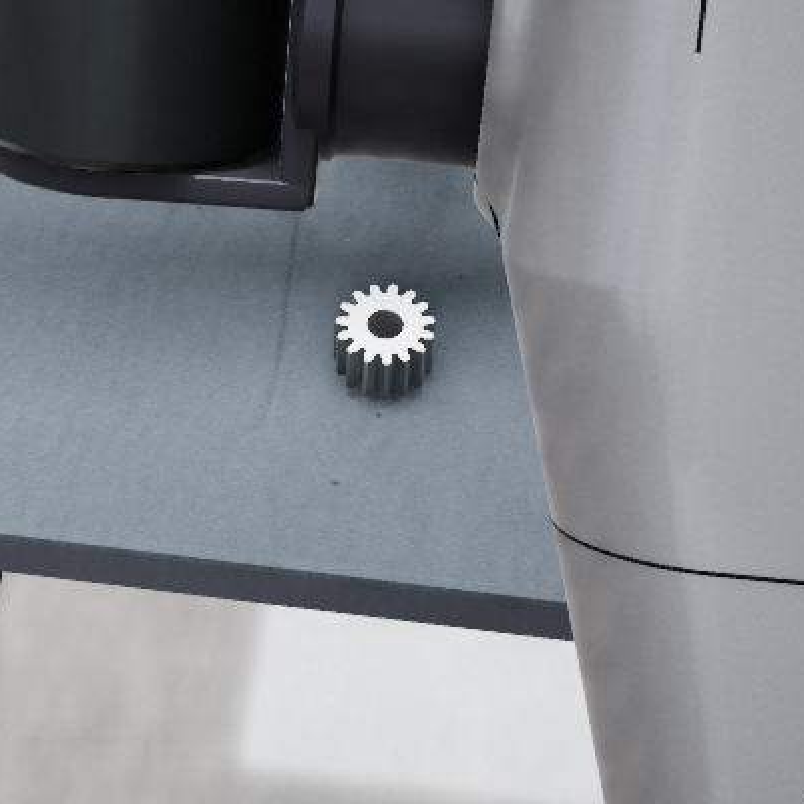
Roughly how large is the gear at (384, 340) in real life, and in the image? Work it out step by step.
Real span ≈ 4.5 cm
Edges: (384, 293), (384, 399)
Apparent span = 399 − 293 = 106 px
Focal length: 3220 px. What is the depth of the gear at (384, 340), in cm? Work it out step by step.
Distance = focal length × real span ÷ apparent span = 3220 × 4.5 ÷ 106 = 136.7 cm
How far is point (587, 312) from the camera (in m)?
0.808
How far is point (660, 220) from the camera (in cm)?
79.4
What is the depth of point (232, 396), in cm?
135.7
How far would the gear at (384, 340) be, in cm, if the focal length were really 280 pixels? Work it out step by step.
Distance = focal length × real span ÷ apparent span = 280 × 4.5 ÷ 106 = 11.9 cm
